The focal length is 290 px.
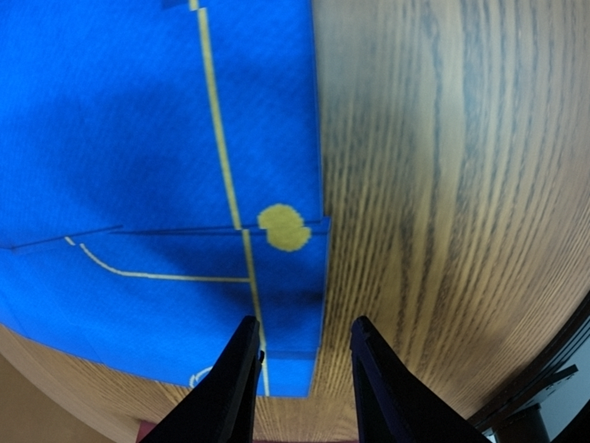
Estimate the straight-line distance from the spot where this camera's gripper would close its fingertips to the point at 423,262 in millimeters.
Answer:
59

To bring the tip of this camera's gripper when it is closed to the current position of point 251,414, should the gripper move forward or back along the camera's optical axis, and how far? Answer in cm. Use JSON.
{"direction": "back", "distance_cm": 2.1}

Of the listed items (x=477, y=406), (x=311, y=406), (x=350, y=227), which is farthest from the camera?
(x=477, y=406)

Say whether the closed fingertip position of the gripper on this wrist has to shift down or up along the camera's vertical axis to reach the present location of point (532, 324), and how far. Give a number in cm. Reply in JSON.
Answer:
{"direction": "down", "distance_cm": 3.8}

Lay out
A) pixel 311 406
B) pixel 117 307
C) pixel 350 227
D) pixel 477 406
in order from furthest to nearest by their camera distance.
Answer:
pixel 477 406 → pixel 311 406 → pixel 117 307 → pixel 350 227

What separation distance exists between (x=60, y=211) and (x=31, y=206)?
1.9 centimetres

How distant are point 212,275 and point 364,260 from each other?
6.4 cm

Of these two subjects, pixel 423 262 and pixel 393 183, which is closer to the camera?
pixel 393 183

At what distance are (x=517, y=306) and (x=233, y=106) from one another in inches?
7.76

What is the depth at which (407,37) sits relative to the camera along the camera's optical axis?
0.229 feet

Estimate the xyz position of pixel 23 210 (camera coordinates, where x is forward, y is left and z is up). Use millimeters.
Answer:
(90, 127, 5)

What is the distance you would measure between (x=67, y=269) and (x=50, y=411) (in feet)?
1.796

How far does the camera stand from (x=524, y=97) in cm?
7.6

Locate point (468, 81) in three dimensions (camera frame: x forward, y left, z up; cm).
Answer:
(7.6, -5.8, 4.7)

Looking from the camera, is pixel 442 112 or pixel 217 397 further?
pixel 442 112

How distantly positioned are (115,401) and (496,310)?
39.7 cm

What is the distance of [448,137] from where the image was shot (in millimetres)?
87

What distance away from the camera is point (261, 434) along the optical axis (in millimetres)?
269

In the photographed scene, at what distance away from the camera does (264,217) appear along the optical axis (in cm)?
10.0

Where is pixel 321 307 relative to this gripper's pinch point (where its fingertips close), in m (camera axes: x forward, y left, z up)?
(0.019, -0.008, 0.002)

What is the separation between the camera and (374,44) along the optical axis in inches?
2.83

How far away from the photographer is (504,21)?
0.202 feet

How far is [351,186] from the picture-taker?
9.8 cm

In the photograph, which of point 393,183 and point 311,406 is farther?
point 311,406

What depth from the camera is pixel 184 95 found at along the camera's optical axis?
0.250 feet

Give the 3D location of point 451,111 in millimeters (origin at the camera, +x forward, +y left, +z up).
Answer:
(82, -53, 37)

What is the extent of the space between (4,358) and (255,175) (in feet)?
1.832
